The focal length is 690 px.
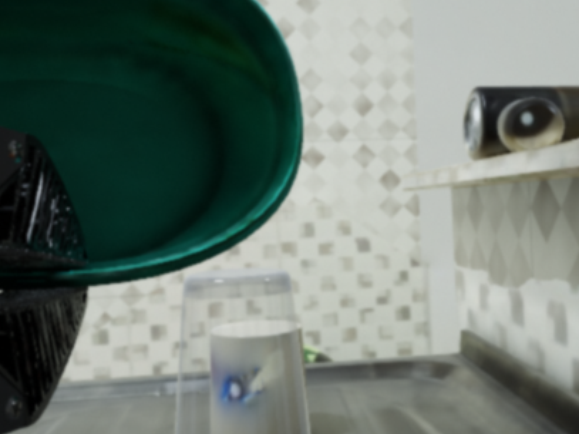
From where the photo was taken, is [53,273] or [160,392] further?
[160,392]

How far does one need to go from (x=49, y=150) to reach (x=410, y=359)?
0.562 metres

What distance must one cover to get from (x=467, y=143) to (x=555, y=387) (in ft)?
0.708

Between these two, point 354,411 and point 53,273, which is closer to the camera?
point 53,273

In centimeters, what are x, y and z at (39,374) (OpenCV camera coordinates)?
(-5.4, 3.4, 15.6)

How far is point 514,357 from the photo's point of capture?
61.0 cm

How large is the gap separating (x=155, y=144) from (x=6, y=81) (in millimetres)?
53

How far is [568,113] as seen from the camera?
555 mm

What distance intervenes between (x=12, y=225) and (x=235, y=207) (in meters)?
0.084

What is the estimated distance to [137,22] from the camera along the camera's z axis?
23.5 centimetres

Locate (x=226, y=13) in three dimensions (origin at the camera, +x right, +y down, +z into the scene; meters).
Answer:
(-0.020, -0.064, 0.219)

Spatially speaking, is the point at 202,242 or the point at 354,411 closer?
the point at 202,242

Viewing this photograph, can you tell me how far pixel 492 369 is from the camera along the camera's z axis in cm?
64.6

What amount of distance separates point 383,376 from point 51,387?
1.899 ft

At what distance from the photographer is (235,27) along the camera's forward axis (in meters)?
0.220

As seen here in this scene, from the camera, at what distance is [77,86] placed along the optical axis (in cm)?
24.7

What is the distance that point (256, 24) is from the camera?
0.702 feet

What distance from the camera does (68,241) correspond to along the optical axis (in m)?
0.178

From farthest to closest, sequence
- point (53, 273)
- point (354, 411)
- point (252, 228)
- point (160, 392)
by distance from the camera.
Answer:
point (160, 392) → point (354, 411) → point (252, 228) → point (53, 273)

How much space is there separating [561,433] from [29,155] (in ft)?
1.455

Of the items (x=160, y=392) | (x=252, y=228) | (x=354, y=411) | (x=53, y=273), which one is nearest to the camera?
(x=53, y=273)

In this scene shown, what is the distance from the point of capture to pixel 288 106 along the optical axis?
214 mm

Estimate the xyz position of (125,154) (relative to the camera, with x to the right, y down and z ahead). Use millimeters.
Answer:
(-57, -22, 249)
